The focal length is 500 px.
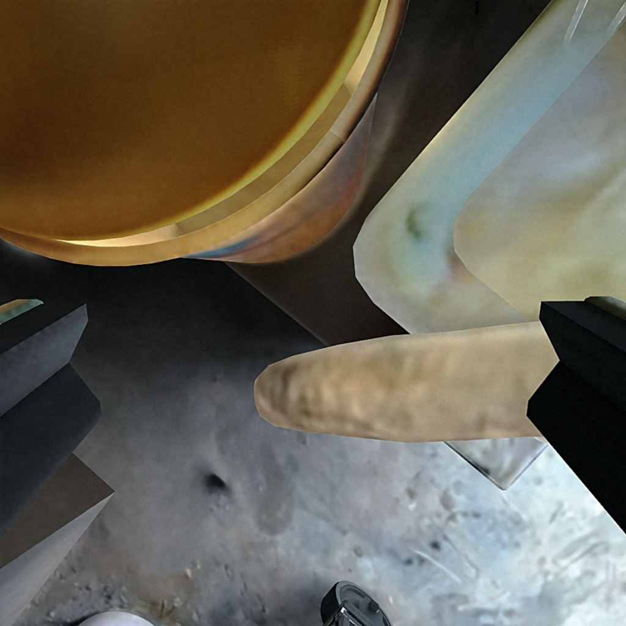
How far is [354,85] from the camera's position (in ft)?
1.633

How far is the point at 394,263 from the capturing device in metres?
0.247

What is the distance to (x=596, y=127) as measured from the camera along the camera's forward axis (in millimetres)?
225

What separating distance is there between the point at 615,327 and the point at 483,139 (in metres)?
0.192

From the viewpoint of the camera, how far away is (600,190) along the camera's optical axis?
0.739 ft

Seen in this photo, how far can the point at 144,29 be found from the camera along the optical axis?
231 millimetres

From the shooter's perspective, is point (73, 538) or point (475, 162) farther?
point (73, 538)

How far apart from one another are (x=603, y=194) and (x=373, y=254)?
10.9cm

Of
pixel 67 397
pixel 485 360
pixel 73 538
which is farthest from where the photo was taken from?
pixel 73 538

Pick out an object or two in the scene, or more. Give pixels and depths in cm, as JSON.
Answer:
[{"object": "wooden stick", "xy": [369, 381], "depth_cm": 22.3}]

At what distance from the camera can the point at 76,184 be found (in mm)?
236

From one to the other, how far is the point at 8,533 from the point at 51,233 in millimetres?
759

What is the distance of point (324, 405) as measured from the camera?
231 millimetres

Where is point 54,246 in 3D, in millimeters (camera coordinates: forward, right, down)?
(266, -139, -36)

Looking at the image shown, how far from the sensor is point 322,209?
0.392m

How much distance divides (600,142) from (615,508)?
21.4 centimetres

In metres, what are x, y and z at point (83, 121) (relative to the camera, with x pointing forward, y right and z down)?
(0.235, -0.109, -0.091)

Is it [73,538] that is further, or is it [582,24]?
[73,538]
